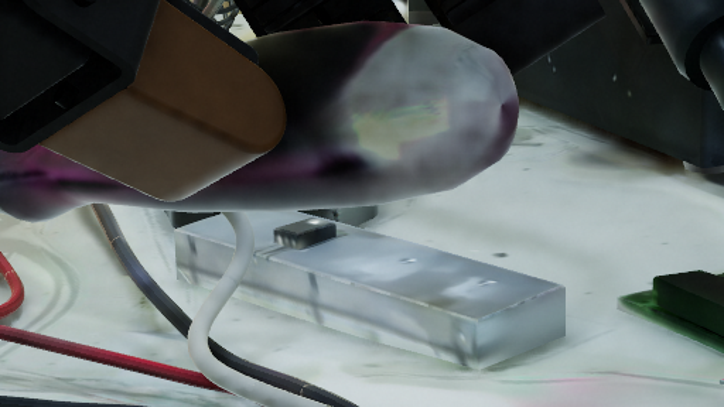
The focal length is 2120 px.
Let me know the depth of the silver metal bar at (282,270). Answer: 22.5 in
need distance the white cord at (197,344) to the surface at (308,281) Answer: 2.7 in
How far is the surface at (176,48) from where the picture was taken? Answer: 12.5 in
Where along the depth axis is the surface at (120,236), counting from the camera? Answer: 22.6 in
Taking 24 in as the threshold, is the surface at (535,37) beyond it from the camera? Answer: no
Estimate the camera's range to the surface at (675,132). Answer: 27.5 in
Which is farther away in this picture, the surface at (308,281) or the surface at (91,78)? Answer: the surface at (308,281)
